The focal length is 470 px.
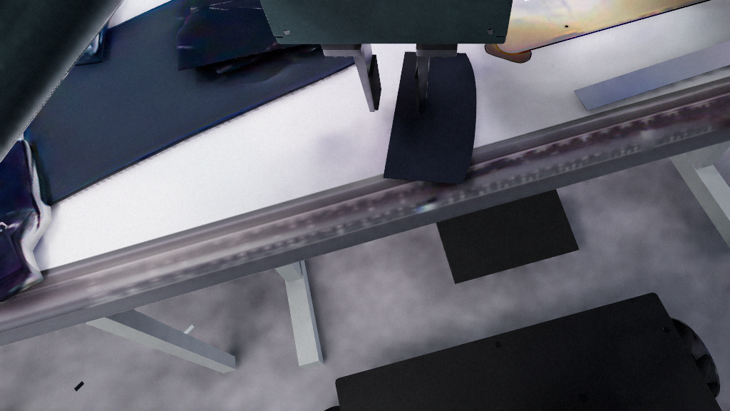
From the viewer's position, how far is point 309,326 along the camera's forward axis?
40.93 inches

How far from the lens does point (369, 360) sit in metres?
1.038

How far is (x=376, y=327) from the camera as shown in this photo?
3.508 feet

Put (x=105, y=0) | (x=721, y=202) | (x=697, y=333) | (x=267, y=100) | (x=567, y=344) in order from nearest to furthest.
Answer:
(x=105, y=0) < (x=267, y=100) < (x=567, y=344) < (x=697, y=333) < (x=721, y=202)

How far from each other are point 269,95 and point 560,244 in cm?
82.2

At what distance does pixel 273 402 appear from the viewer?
1.025 m

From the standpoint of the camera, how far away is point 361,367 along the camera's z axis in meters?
1.034

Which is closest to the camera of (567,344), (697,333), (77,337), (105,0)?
(105,0)

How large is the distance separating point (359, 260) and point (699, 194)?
0.806 m

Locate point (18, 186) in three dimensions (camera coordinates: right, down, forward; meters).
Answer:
(-0.287, -0.016, 0.390)

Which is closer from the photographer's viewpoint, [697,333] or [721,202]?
[697,333]

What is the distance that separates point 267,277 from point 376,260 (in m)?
0.272

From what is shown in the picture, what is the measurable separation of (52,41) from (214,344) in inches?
42.10

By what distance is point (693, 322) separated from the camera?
0.986 metres

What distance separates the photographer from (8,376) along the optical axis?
1.132 metres

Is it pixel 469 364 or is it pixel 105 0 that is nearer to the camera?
pixel 105 0

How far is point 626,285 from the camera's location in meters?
1.038

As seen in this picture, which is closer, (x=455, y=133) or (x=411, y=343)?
(x=455, y=133)

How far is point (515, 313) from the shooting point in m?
1.042

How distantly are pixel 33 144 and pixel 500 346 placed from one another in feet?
2.235

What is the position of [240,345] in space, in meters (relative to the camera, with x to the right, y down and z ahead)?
(-0.288, 0.324, 1.091)

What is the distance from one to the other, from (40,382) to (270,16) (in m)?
1.205

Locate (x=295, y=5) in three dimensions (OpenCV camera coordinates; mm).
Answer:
(-43, -123, 289)
